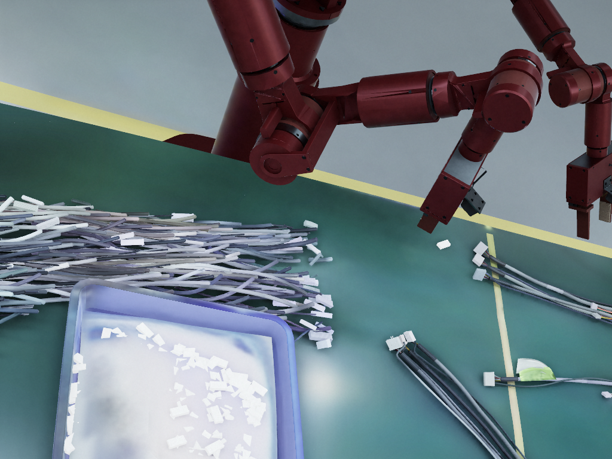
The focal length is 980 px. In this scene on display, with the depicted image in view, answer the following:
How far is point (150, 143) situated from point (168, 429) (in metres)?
0.48

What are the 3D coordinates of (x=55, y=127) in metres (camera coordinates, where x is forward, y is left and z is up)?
(1.365, 0.350, 0.143)

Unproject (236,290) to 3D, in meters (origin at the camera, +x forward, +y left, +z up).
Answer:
(1.233, 0.088, -0.077)

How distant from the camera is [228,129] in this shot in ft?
5.67

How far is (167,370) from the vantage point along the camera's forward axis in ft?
3.64

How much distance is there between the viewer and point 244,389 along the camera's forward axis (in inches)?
44.54

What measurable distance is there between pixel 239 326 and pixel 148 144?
1.104 ft

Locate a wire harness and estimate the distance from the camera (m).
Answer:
(532, 369), 1.327 m

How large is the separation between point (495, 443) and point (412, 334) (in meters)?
0.17

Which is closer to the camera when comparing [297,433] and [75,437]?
[75,437]

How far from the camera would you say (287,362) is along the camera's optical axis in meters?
1.18

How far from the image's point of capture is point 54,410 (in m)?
1.08

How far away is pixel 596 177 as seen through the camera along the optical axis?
1756 mm

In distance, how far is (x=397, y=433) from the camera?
3.954 ft

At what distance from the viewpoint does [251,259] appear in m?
1.32

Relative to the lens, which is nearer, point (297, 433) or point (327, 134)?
point (297, 433)

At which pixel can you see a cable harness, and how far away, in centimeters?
(606, 314), 144.7 centimeters

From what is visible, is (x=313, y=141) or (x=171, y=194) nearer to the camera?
(x=313, y=141)

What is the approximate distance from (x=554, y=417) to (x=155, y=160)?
0.65 metres
